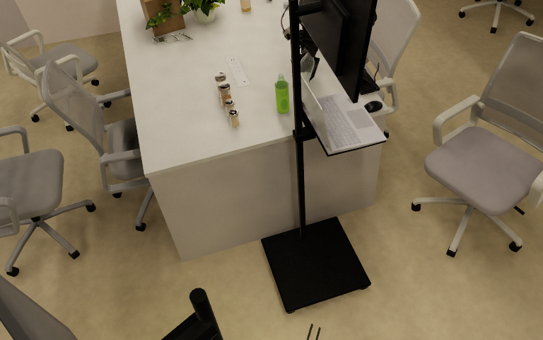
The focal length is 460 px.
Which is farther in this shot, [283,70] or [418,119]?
[418,119]

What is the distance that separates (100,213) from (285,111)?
142.6 cm

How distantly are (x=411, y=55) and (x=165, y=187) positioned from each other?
99.60 inches

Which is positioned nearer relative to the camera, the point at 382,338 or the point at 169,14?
the point at 382,338

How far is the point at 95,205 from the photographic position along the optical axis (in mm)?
2925

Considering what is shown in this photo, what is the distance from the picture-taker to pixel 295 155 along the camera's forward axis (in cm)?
224.9

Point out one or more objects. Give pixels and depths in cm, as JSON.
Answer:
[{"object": "green drink bottle", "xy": [283, 92], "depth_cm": 213.6}, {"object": "flat white strip", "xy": [237, 65], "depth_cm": 254.6}, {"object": "open laptop", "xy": [346, 124], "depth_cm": 197.6}, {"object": "potted plant", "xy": [206, 13], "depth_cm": 275.5}]

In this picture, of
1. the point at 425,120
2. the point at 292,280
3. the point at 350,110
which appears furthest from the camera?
the point at 425,120

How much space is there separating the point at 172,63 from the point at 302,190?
1.07m

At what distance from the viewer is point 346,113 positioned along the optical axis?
202.8 centimetres

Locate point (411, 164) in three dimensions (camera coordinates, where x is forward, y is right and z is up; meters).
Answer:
(2.959, 0.900, 0.034)

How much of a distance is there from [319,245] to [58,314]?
4.704 feet

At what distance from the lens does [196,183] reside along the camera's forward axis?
218.0cm

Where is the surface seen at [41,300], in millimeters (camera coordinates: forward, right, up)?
(2490, -1248, -707)

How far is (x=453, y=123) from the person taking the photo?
3.19 m

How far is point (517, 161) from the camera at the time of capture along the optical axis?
7.481 feet

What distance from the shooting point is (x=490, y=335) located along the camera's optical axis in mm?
2187

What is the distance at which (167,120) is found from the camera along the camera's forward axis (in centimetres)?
227.1
